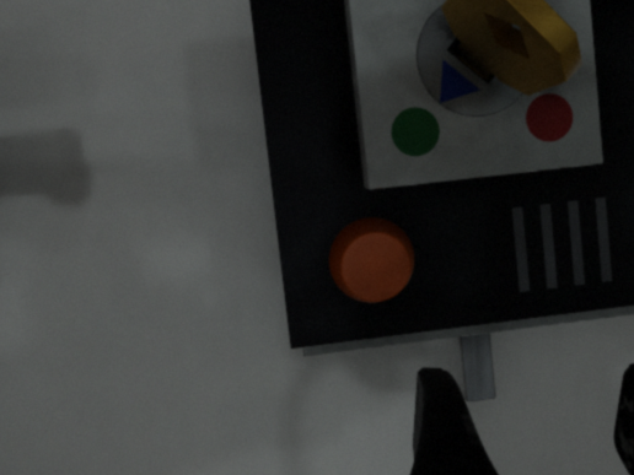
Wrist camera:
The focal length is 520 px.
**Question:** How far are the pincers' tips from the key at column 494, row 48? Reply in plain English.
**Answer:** My estimate: 0.079 m.

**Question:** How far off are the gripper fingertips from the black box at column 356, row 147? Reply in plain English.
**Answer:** About 0.076 m.

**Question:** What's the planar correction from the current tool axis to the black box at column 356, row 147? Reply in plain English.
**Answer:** The in-plane displacement from the gripper axis to the black box at column 356, row 147 amounts to 0.037 m to the left and 0.052 m up.

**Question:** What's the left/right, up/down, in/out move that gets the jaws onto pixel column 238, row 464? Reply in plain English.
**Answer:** 0.082 m to the left, 0.076 m down and 0.075 m forward to reach pixel column 238, row 464.

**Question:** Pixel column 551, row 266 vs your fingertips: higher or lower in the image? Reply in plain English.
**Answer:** Pixel column 551, row 266 is higher in the image.

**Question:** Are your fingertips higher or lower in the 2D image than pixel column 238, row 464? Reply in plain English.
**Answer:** The fingertips are higher in the 2D image.

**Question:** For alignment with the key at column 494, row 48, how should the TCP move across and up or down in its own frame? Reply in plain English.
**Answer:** To line the gripper up with the key at column 494, row 48 in its own frame, it should move 0.009 m to the left and 0.077 m up.

